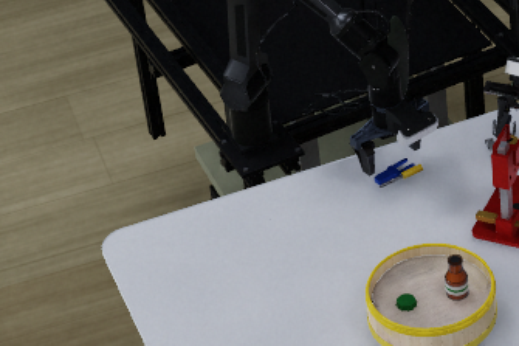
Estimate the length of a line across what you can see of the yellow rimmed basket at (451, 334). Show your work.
Physical span: about 21.5 cm
Opposite edges: (365, 294), (495, 294)
Span in the image = 495 - 365 = 130 px
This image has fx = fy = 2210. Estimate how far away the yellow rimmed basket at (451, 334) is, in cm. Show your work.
Distance from the camera = focal length * physical span / span in the image = 2210 * 21.5 / 130 = 365.5 cm
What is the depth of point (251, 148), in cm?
401.5
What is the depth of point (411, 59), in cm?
426.1
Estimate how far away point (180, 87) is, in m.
4.203
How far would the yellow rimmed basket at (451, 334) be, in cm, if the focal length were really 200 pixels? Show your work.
Distance from the camera = focal length * physical span / span in the image = 200 * 21.5 / 130 = 33.1 cm
